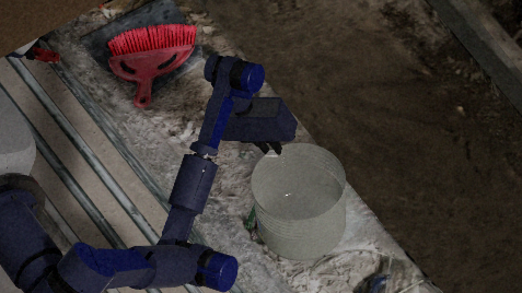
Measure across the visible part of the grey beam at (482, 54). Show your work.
True span ≈ 7.8 cm
Endpoints: (471, 63), (497, 43)
Apparent span = √((497 − 471)² + (63 − 43)²) = 33 px
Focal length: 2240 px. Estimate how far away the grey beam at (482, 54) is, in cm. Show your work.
Distance = focal length × true span / apparent span = 2240 × 7.8 / 33 = 529.5 cm
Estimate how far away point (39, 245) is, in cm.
363.1
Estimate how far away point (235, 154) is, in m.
4.435
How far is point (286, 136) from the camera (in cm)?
410.9
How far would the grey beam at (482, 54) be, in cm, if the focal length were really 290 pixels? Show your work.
Distance = focal length × true span / apparent span = 290 × 7.8 / 33 = 68.5 cm
